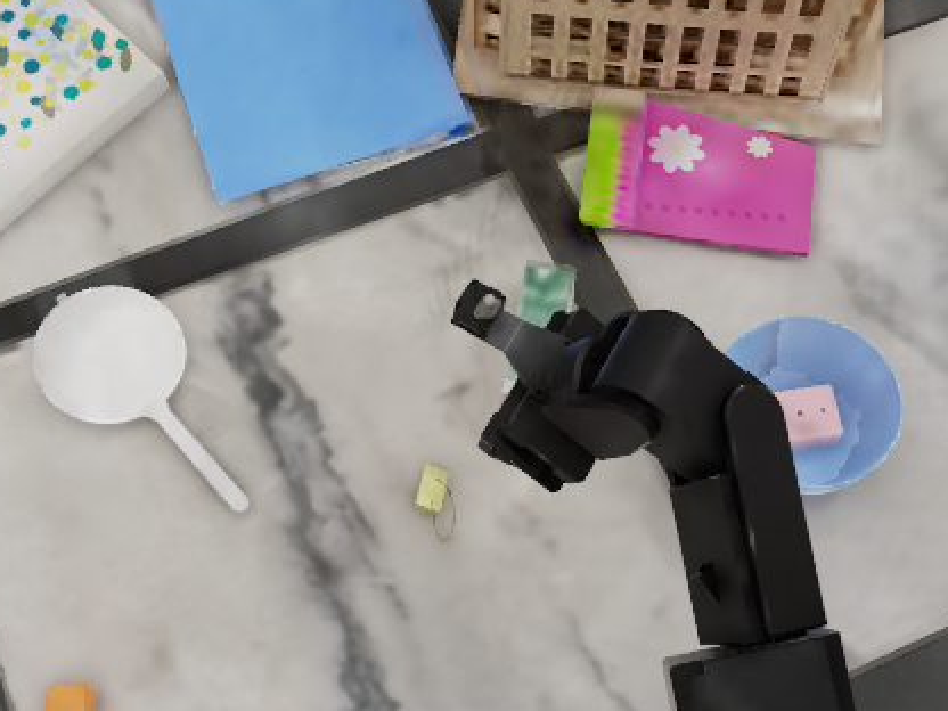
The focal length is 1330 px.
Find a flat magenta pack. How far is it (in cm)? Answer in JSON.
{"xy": [634, 151], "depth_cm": 118.8}
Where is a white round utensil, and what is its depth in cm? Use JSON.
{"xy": [105, 379], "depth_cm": 108.5}
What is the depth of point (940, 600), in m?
1.049
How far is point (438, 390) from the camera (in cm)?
110.0
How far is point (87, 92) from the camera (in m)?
1.175
